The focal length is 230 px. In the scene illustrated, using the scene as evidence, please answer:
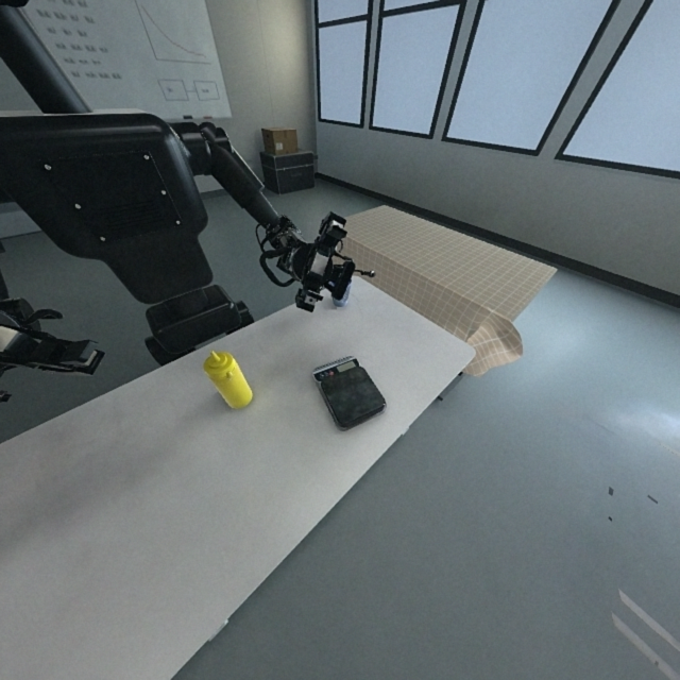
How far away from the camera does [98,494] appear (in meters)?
0.471

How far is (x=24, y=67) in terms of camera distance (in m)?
0.357

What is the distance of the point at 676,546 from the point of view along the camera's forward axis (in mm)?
1007

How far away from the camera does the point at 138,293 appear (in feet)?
2.008

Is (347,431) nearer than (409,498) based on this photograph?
Yes

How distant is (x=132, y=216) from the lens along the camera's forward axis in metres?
0.496

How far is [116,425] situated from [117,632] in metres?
0.386

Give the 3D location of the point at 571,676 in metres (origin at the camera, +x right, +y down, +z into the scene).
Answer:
(0.791, 1.151, 0.774)

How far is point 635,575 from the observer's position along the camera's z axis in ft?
3.092

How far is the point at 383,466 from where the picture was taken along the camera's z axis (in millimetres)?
1189

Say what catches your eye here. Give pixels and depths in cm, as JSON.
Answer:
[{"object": "yellow seasoning bottle", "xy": [228, 387], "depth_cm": 52.5}]

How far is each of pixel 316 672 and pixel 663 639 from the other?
4.181 ft

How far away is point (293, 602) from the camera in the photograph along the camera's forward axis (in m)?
0.867

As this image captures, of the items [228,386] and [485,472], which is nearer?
[228,386]

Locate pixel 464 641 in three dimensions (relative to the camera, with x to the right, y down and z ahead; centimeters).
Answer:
(45.1, 108.9, 81.7)

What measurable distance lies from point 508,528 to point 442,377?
0.943 m

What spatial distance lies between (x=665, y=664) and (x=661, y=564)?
0.338 metres

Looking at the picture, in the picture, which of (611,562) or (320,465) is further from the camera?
(611,562)
